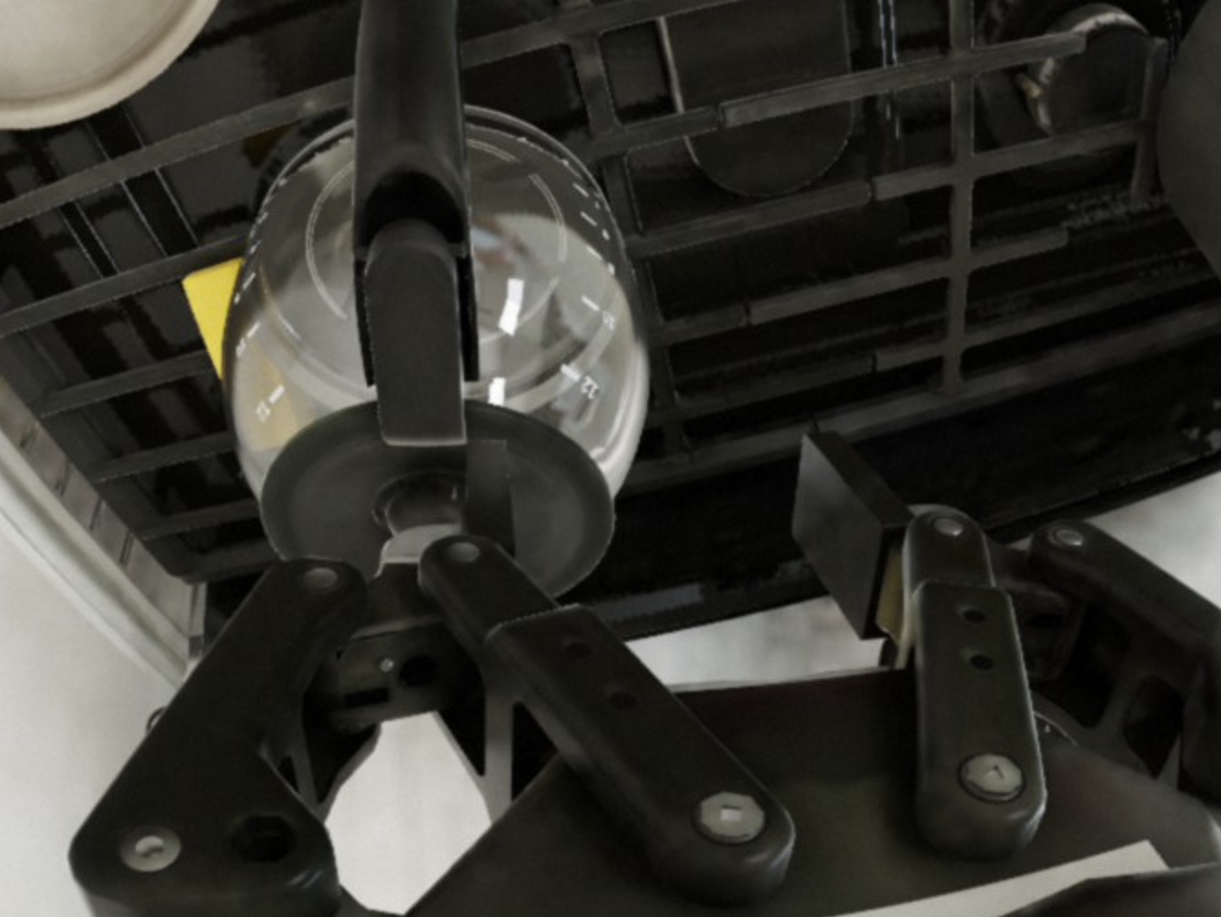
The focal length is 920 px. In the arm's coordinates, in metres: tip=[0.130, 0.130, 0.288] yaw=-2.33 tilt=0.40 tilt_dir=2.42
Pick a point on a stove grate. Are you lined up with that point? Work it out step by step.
Stove grate: pixel (677, 466)
Where the gripper would land: (539, 1)
Offset right in the picture ≈ 0.075 m
Offset up in the picture ≈ -0.221 m
Picture right, in the arm's axes = (cos(yaw), sin(yaw)) = (cos(-2.33), sin(-2.33)) = (-0.688, -0.725)
Picture up, in the arm's axes = (-sin(yaw), cos(yaw)) = (0.725, -0.688)
Move = offset right × picture right + offset up × picture up = 0.075 × (-0.688, -0.725) + (-0.221) × (0.725, -0.688) = (-0.212, 0.098) m
Goal = tip + move = (0.130, 0.130) + (-0.212, 0.098) = (-0.082, 0.228) m
Distance to move = √((-0.212)² + 0.098²) = 0.234 m
Lined up (within 0.02 m)? 0.234 ≥ 0.02, so no
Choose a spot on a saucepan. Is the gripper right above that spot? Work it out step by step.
Saucepan: pixel (1210, 123)
Where the gripper would land: (539, 1)
Offset right in the picture ≈ 0.264 m
Offset up in the picture ≈ 0.014 m, after correcting for the viewing angle (in raw pixels, the point is below the landing spot)
Picture right, in the arm's axes = (cos(yaw), sin(yaw)) = (cos(-2.33), sin(-2.33)) = (-0.688, -0.725)
Picture up, in the arm's axes = (-sin(yaw), cos(yaw)) = (0.725, -0.688)
Move = offset right × picture right + offset up × picture up = 0.264 × (-0.688, -0.725) + 0.014 × (0.725, -0.688) = (-0.171, -0.201) m
Goal = tip + move = (0.130, 0.130) + (-0.171, -0.201) = (-0.041, -0.071) m
Distance to move = √((-0.171)² + (-0.201)²) = 0.264 m
Lined up (within 0.02 m)? 0.264 ≥ 0.02, so no
